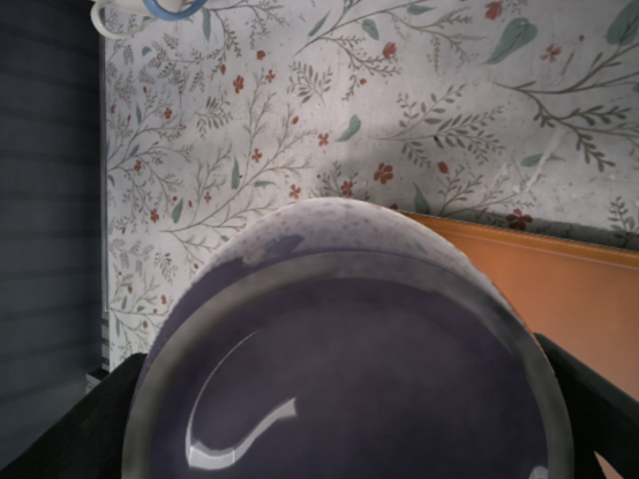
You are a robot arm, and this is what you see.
**Question:** Along the viewing direction, how far away is the spot at pixel column 29, row 281?
**Answer:** Approximately 61.7 cm.

**Question:** The spot at pixel column 29, row 281 from the spot at pixel column 279, row 187, distance?
**Answer:** Straight line: 45.2 cm.

**Question:** How far into the scene is the spot at pixel column 278, row 463, counting from the camera?
**Answer:** I'd say 7.1 cm.

**Question:** Work out how far the spot at pixel column 421, row 124 is from the camera's viewpoint.
**Answer:** Roughly 30.7 cm from the viewpoint.

**Question:** How distant is the spot at pixel column 490, row 456 from the spot at pixel column 28, row 141?
**Answer:** Somewhere around 71.9 cm.

**Question:** Between the spot at pixel column 278, row 463 and the spot at pixel column 421, row 124, how far is it?
**Answer:** I get 27.9 cm.

**Question:** Which is nearer to us in this shot, the spot at pixel column 279, row 187 or the spot at pixel column 490, row 456?
**Answer:** It looks like the spot at pixel column 490, row 456 is nearer.

**Question:** what depth is the spot at pixel column 99, row 458 at
**Answer:** It's roughly 7.4 cm from the lens.

